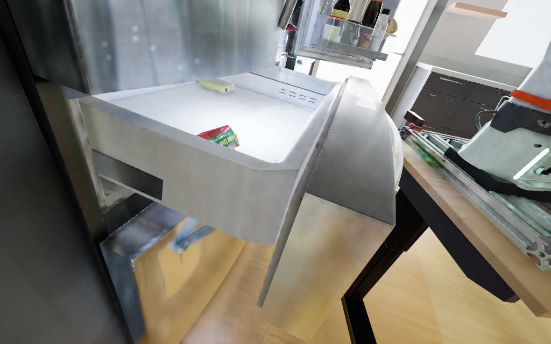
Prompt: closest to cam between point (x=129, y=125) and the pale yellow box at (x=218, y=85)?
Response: Point (x=129, y=125).

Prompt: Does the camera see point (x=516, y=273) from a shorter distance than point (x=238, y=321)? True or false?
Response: True.

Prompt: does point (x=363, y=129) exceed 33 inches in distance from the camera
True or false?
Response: False.

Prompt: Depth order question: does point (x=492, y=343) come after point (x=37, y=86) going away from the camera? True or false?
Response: True.

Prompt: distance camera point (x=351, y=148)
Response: 11.2 inches.

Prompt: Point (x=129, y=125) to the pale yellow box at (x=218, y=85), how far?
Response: 24.3 inches.

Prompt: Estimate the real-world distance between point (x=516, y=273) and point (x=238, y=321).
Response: 32.6 inches.

